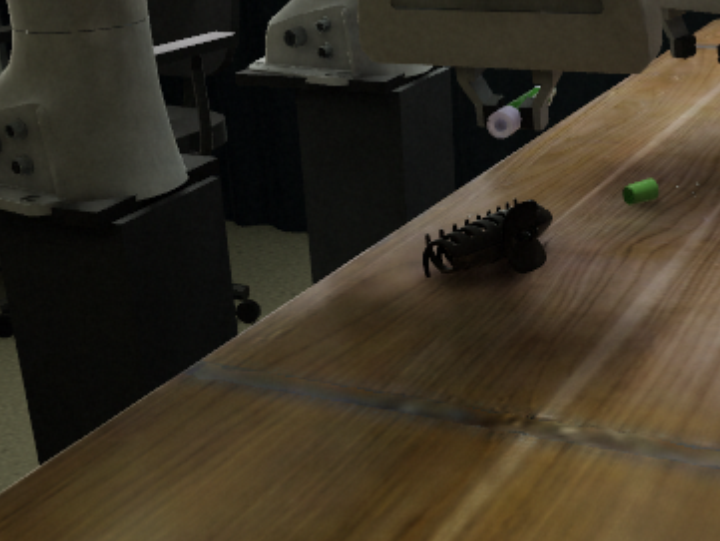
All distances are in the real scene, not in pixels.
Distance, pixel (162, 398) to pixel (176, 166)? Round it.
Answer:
About 16 inches.
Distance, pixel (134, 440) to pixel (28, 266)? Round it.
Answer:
About 18 inches.
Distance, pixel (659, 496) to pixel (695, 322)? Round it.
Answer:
About 8 inches.
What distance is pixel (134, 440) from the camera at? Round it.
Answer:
About 26 inches.
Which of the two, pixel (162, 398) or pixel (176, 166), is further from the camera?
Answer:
Pixel (176, 166).
